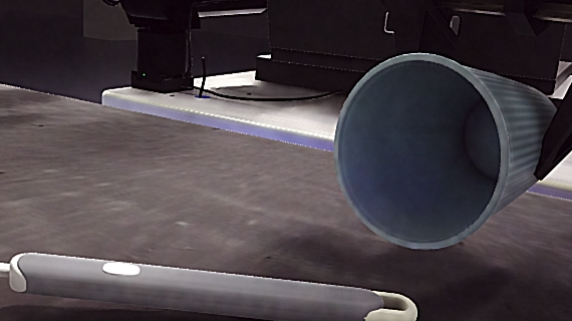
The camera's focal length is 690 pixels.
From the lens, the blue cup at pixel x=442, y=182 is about 14.4 inches away.
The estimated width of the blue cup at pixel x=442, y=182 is 3.6 inches.
